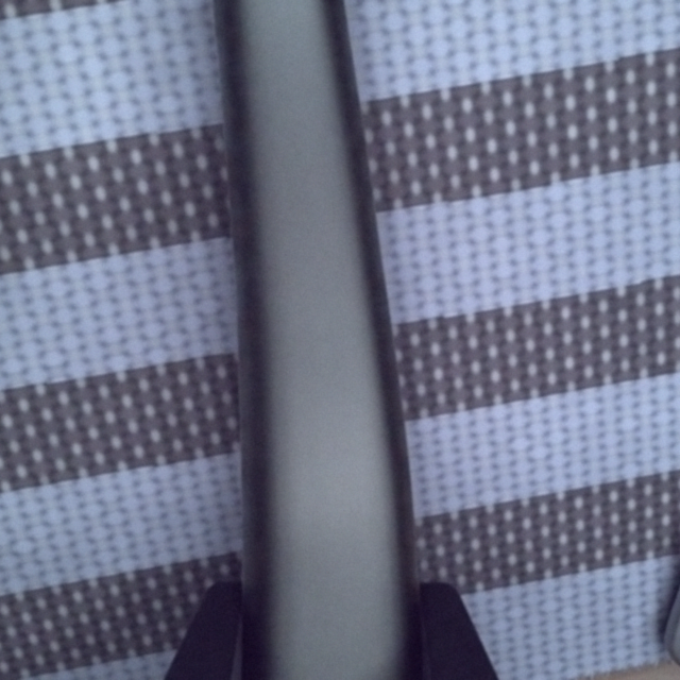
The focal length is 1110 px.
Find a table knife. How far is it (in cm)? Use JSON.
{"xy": [340, 626], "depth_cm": 9.5}
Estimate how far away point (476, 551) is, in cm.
12.3
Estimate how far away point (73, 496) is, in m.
0.115
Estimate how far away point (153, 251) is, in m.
0.106
